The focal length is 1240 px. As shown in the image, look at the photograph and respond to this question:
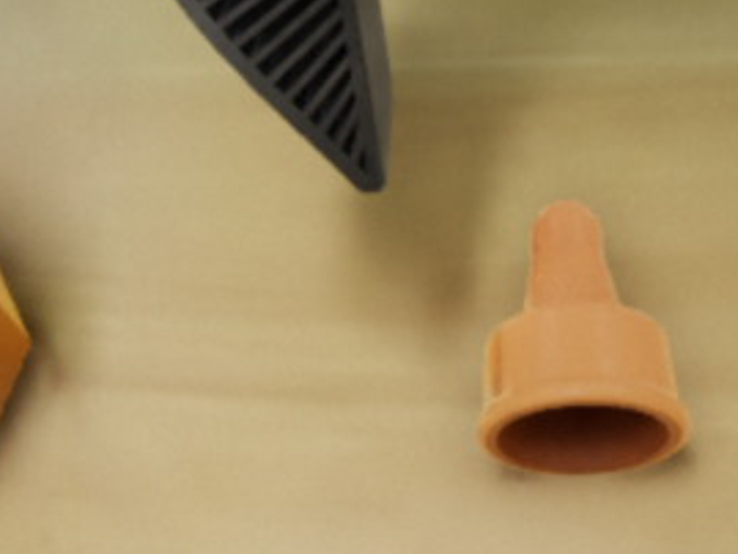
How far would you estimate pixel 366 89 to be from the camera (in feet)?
0.553

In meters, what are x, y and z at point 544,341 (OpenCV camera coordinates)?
(0.027, 0.010, 0.192)

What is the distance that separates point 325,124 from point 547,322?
0.159 feet

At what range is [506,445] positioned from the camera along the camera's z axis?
205 mm

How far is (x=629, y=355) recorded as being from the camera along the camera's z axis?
190mm

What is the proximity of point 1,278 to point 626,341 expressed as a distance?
126 mm

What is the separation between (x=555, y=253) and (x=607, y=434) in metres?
0.032

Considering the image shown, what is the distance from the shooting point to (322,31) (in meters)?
0.164

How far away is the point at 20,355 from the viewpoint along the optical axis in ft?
0.773

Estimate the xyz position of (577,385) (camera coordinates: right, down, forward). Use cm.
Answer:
(3.0, 1.6, 18.5)

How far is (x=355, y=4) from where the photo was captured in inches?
6.35

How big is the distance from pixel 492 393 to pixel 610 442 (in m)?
0.027

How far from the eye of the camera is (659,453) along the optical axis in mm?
202

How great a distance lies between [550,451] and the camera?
211 millimetres

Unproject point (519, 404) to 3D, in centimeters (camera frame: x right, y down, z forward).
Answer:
(2.2, 1.9, 18.8)

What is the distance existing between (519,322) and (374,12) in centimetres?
5.3

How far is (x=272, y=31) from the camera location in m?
0.167
